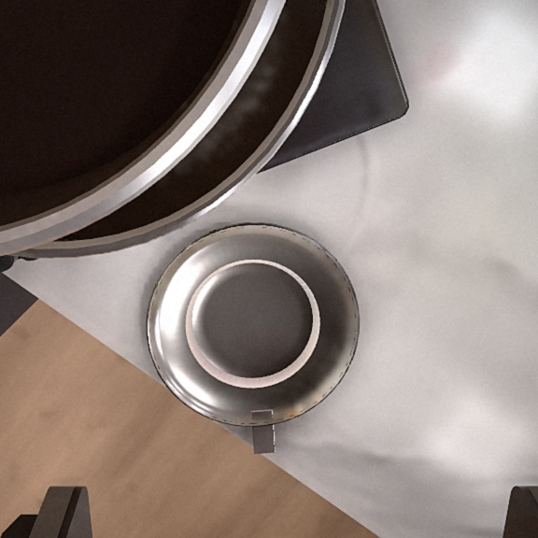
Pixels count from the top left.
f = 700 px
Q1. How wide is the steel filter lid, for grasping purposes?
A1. 72mm

